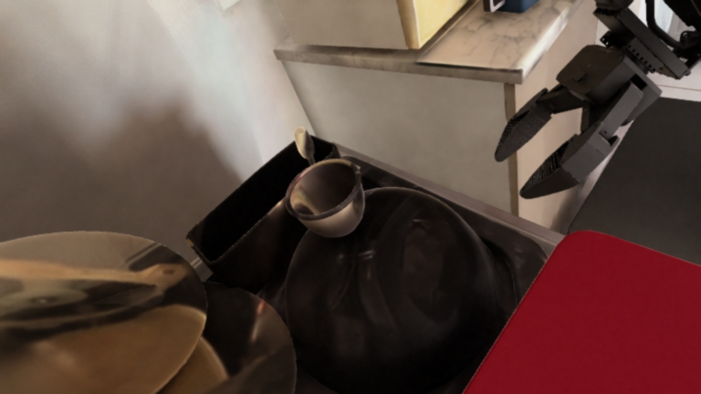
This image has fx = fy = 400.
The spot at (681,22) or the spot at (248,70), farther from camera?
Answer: The spot at (681,22), by depth.
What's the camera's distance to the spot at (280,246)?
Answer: Close to 38.3 cm.
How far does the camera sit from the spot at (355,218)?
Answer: Somewhere near 30.5 cm.
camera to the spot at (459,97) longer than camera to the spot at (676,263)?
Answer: yes
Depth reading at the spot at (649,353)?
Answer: I'd estimate 19.6 cm.
